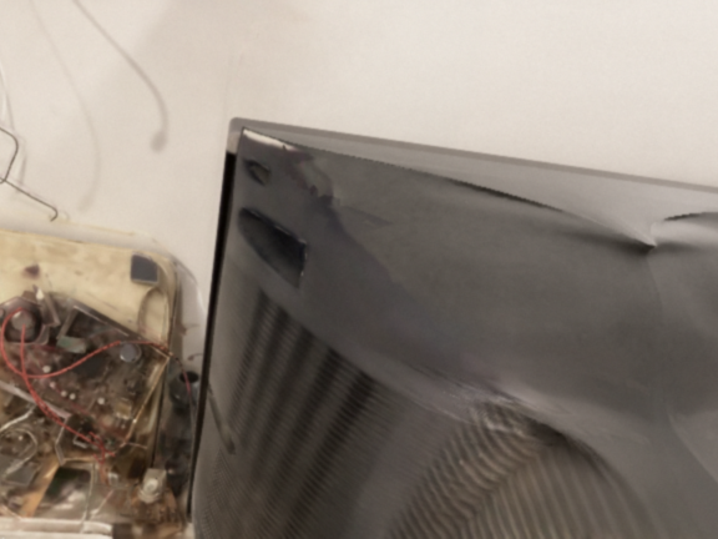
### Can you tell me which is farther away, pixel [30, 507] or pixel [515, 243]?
pixel [30, 507]

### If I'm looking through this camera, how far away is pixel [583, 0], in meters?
~0.757 meters

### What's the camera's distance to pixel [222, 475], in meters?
~0.648 meters

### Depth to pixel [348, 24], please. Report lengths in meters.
~0.762 meters

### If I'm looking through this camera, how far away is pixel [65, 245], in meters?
~0.810 meters

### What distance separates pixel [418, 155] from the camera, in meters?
~0.620 meters

